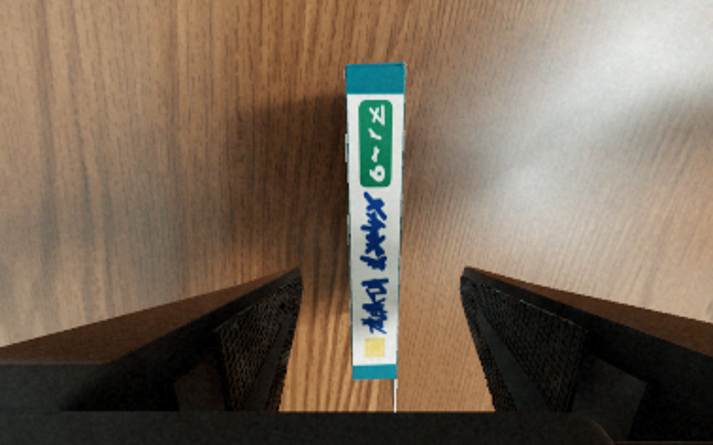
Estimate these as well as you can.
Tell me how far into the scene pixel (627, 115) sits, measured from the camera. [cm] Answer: 16.5
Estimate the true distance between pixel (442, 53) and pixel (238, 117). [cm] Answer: 12.8
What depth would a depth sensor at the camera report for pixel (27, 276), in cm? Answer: 20.9
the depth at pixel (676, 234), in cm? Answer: 19.3
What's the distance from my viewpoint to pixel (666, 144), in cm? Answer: 17.1
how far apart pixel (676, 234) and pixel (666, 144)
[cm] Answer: 6.8
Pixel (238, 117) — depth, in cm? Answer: 16.9
